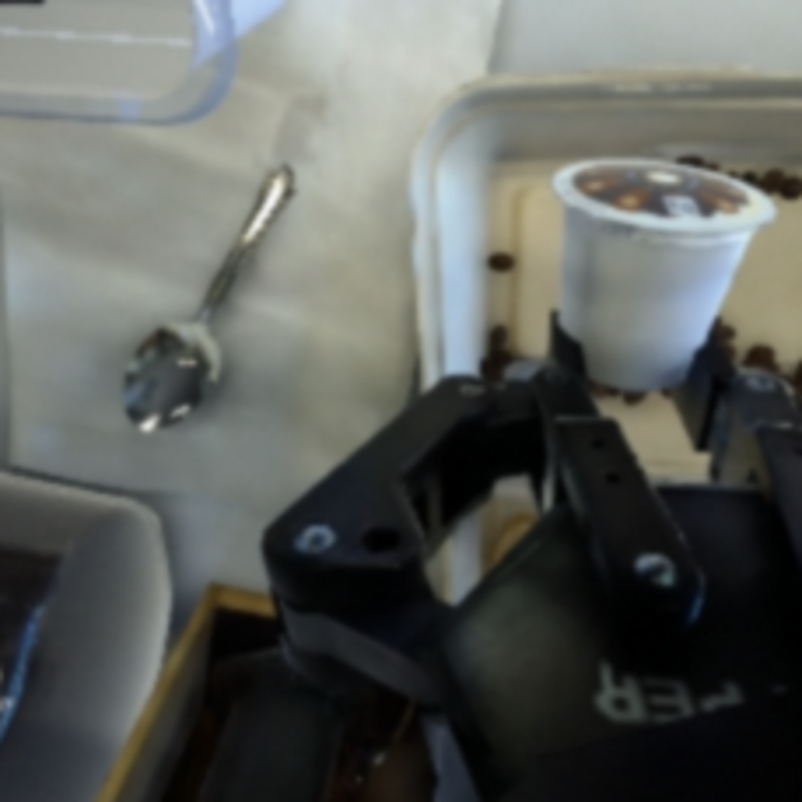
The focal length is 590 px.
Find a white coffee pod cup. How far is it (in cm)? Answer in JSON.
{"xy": [628, 215], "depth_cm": 12.0}
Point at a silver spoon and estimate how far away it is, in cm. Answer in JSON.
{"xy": [152, 401], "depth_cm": 27.5}
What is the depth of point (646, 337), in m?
0.14
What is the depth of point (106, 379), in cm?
28.3
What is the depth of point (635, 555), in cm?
7.7
